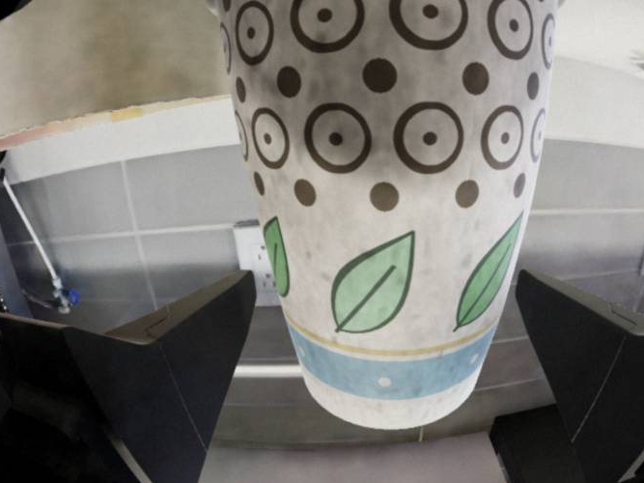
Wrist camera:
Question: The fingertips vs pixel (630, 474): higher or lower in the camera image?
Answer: higher

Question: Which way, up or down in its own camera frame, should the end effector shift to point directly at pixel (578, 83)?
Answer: up

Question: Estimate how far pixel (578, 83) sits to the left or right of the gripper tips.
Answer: 26.4 cm to the right

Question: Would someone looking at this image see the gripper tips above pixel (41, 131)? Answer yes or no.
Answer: no

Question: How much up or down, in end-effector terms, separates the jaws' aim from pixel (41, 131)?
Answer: 6.1 cm up

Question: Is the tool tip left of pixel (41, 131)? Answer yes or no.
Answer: no

